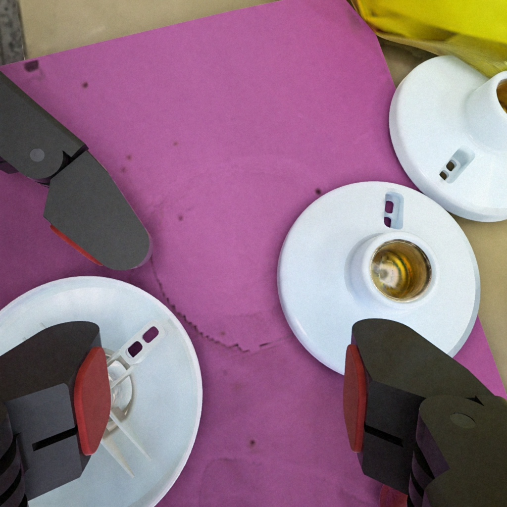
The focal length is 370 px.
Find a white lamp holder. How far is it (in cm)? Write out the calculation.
Pixel: (336, 274)
Endpoints: (277, 290), (475, 258)
Span in the image = √((475 - 277)² + (290 - 258)²) = 201 px
Actual span ≈ 11.2 cm
Depth = focal length × actual span / span in the image = 370 × 11.2 / 201 = 20.6 cm
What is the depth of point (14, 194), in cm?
22.5
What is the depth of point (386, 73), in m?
0.24
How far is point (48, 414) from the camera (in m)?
0.12
